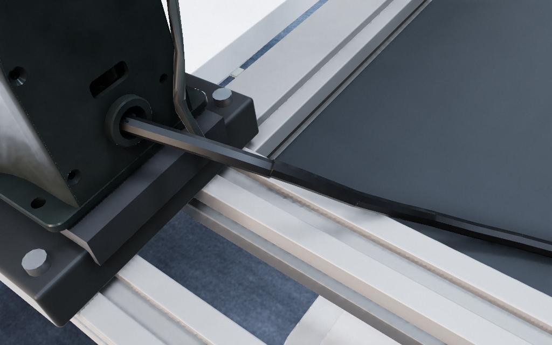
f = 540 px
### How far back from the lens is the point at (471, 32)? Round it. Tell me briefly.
33 centimetres.

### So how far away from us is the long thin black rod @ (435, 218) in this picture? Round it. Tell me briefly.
I'd estimate 21 centimetres.

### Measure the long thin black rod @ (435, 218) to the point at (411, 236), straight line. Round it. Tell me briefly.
approx 2 centimetres

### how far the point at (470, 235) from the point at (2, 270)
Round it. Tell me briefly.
Around 17 centimetres, point to point.

